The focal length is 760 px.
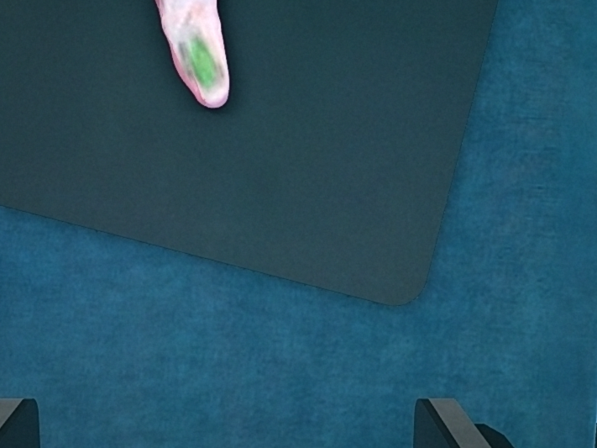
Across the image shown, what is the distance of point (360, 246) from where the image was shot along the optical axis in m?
0.346

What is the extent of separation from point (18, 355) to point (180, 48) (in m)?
0.157

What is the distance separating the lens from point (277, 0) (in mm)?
351

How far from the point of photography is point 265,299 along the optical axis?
1.132ft

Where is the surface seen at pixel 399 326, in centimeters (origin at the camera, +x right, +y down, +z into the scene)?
(4.5, 4.6, 34.7)

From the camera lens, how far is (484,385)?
1.139ft

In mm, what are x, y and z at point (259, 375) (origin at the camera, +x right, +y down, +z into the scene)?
(-18, 68, 343)

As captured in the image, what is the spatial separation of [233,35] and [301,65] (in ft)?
0.112

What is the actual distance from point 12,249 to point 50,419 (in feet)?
0.260

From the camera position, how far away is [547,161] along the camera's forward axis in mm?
355

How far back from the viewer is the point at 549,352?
350 millimetres

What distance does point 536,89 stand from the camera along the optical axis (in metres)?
0.357

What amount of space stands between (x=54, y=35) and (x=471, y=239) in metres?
0.213

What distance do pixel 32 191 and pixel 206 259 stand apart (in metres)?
0.086

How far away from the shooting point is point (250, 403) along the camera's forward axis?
342 mm

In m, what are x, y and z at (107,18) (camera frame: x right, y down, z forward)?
(-0.088, -0.095, 0.347)

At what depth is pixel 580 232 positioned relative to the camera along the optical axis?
35.3 cm
